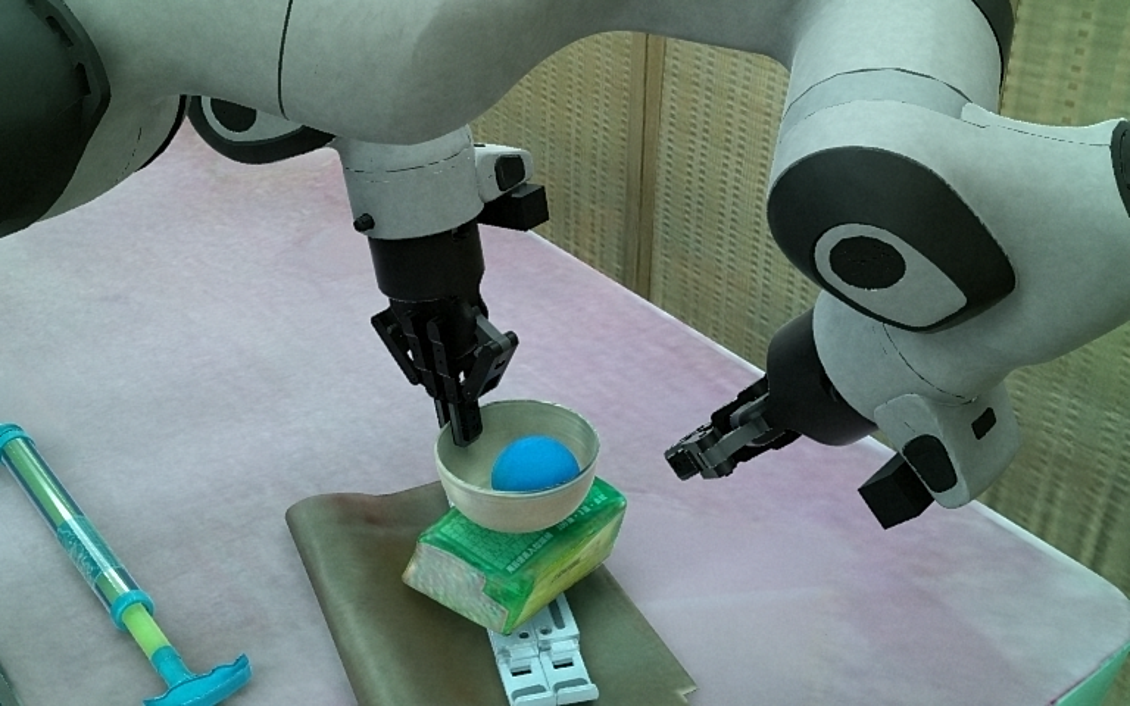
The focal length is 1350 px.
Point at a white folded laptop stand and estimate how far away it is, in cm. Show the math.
Position in the image: (520, 653)
Opposite edges: (499, 672), (578, 645)
Apparent size = sqrt((578 - 499)^2 + (672 - 645)^2) = 83 px
True size ≈ 5.9 cm
Distance from the camera = focal length * true size / apparent size = 1350 * 5.9 / 83 = 96.0 cm
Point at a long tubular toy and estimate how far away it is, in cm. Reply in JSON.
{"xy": [125, 611], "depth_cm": 98.2}
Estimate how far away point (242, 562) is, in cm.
105.6
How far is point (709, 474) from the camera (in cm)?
75.0
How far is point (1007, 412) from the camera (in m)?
0.695
